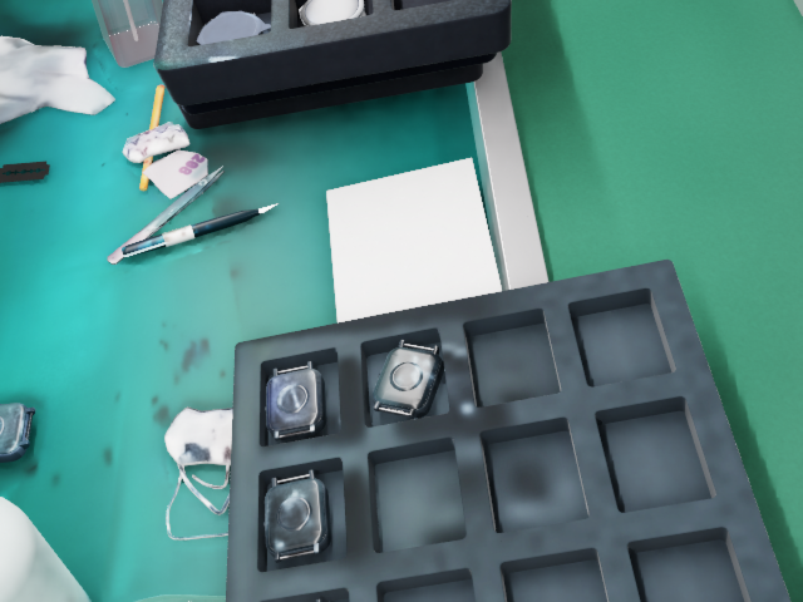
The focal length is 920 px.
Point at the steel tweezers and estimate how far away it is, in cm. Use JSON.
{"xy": [193, 193], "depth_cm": 76.2}
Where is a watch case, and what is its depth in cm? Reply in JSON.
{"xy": [409, 379], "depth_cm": 59.6}
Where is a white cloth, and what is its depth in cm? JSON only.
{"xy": [44, 85], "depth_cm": 84.7}
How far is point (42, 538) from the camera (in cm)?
47.8
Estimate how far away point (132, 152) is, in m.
0.784
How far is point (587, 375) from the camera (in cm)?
58.6
